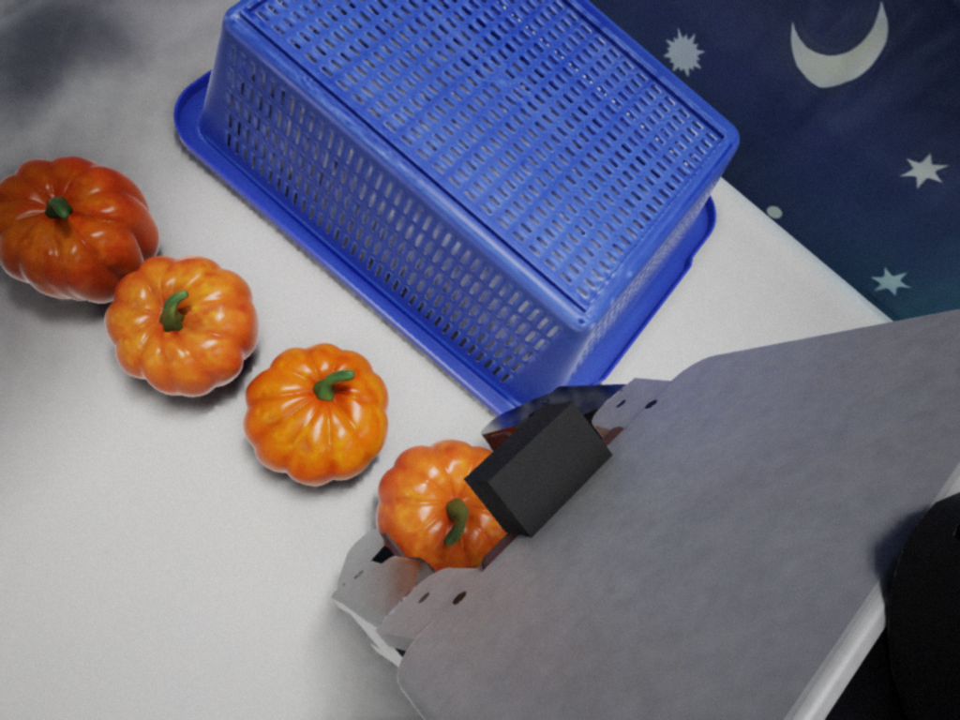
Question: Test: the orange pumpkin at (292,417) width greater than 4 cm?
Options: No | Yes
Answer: Yes

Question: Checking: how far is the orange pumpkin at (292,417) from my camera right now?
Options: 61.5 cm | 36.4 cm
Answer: 36.4 cm

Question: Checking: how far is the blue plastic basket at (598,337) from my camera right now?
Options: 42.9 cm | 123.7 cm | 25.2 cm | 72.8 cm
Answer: 42.9 cm

